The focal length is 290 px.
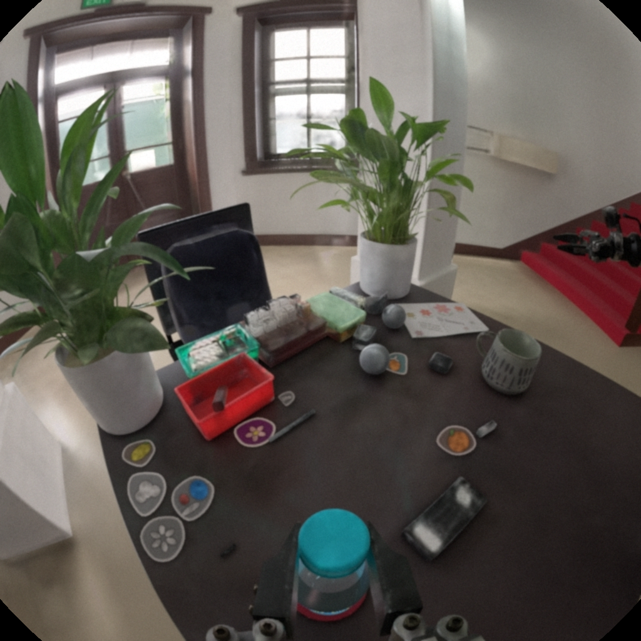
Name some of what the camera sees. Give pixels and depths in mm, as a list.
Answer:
- potted plant (389, 259): 714 mm
- gray cup (509, 373): 446 mm
- red plastic tray box (198, 393): 461 mm
- brown box (292, 337): 577 mm
- sticker (149, 487): 322 mm

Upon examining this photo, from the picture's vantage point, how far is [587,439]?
34.7 centimetres

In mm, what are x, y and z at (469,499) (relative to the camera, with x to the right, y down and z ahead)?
(194, 233, 297)

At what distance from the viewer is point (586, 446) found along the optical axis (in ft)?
1.102

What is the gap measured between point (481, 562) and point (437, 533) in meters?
0.078

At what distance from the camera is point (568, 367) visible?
1.690 feet

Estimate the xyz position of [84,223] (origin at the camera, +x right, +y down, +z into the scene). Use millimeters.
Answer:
(-323, -133, 294)

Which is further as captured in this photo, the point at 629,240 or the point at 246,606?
the point at 629,240

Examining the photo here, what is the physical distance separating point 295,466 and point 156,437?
23.5 cm

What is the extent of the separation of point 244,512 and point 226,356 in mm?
281

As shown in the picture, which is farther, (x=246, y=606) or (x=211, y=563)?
(x=211, y=563)

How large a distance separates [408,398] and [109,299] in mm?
510

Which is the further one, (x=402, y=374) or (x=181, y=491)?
(x=402, y=374)

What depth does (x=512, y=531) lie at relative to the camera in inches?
10.11

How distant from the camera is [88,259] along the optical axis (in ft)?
0.653

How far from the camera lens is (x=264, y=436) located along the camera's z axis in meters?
0.418

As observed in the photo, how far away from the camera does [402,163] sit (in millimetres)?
669

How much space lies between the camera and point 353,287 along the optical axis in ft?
2.788
